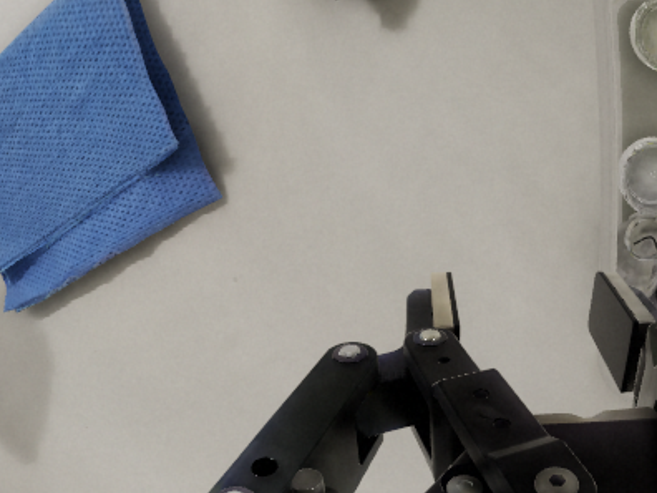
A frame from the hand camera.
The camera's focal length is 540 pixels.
Question: Camera-to-clear cap located at <654, 29> range?
A) 17.1 cm
B) 33.9 cm
Answer: A)

Question: What's the depth to the blue folded cloth located at <97, 88>?
A) 42.5 cm
B) 128.8 cm
C) 74.0 cm
D) 24.4 cm
Answer: D)

Question: Guess how far pixel <123, 27> is from the lens.
A) 46.0 cm
B) 22.5 cm
C) 94.0 cm
D) 11.0 cm
Answer: B)

Question: How much deeper does pixel <249, 334> sit in the image than pixel <531, 5>?
A) 4.9 cm
B) 9.1 cm
Answer: B)

Question: For this image, determine the depth of pixel <377, 317>.
A) 39.5 cm
B) 25.3 cm
Answer: B)

Question: From this vantage point, how far off is pixel <180, 296>?
A) 28.4 cm
B) 14.8 cm
Answer: A)

Question: Give me the depth of pixel <311, 78>.
A) 60.4 cm
B) 36.8 cm
C) 99.0 cm
D) 22.5 cm
Answer: D)

